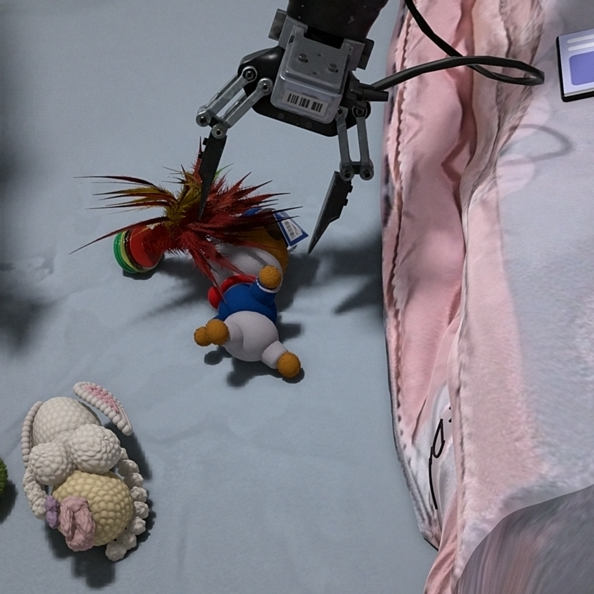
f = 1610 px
Between the spot at pixel x=546, y=96 and the cream crochet bunny plush seen at x=100, y=498, the distance is 416 millimetres.
In camera coordinates, the cream crochet bunny plush seen at x=100, y=498 has a depth of 1016 millimetres.
The segment joining the spot at pixel x=271, y=237 and the spot at pixel x=397, y=388 has a length of 142 millimetres.
By my estimate, the spot at pixel x=358, y=20 is 1044 millimetres from the camera.
The spot at pixel x=443, y=352 sits 1058 millimetres from the camera.
In camera coordinates, the spot at pixel x=112, y=410 has a depth of 1057 millimetres.
